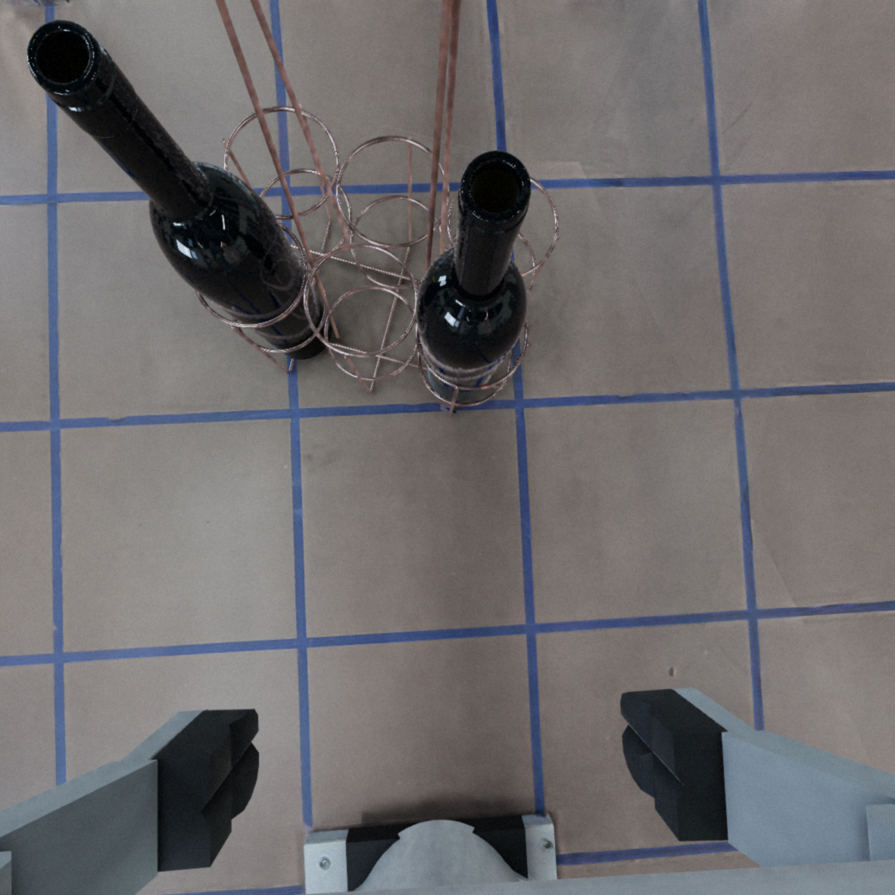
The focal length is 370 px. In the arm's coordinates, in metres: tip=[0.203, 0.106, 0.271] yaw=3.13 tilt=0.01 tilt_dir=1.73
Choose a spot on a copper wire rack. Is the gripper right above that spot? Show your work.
Copper wire rack: pixel (453, 15)
Where the gripper would land: (429, 543)
Error right in the picture ≈ 0.013 m
Error up in the picture ≈ 0.231 m
Picture right, in the arm's axes = (cos(yaw), sin(yaw)) = (cos(3.13), sin(3.13)) = (-1.000, 0.012)
Picture up, in the arm's axes = (-sin(yaw), cos(yaw)) = (-0.012, -1.000)
Move = error right × picture right + error up × picture up = 0.013 × (-1.000, 0.012) + 0.231 × (-0.012, -1.000) = (-0.016, -0.231) m
Goal = tip + move = (0.203, 0.106) + (-0.016, -0.231) = (0.187, -0.125) m
Distance to move = √((-0.016)² + (-0.231)²) = 0.232 m
Lined up (within 0.02 m)? 0.232 ≥ 0.02, so no
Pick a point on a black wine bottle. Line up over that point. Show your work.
Black wine bottle: pixel (482, 276)
Where the gripper would land: (429, 543)
Error right in the picture ≈ 0.027 m
Error up in the picture ≈ 0.154 m
Picture right, in the arm's axes = (cos(yaw), sin(yaw)) = (cos(3.13), sin(3.13)) = (-1.000, 0.012)
Picture up, in the arm's axes = (-sin(yaw), cos(yaw)) = (-0.012, -1.000)
Move = error right × picture right + error up × picture up = 0.027 × (-1.000, 0.012) + 0.154 × (-0.012, -1.000) = (-0.029, -0.154) m
Goal = tip + move = (0.203, 0.106) + (-0.029, -0.154) = (0.174, -0.048) m
Distance to move = √((-0.029)² + (-0.154)²) = 0.157 m
Lined up already (within 0.02 m)? 0.157 ≥ 0.02, so no
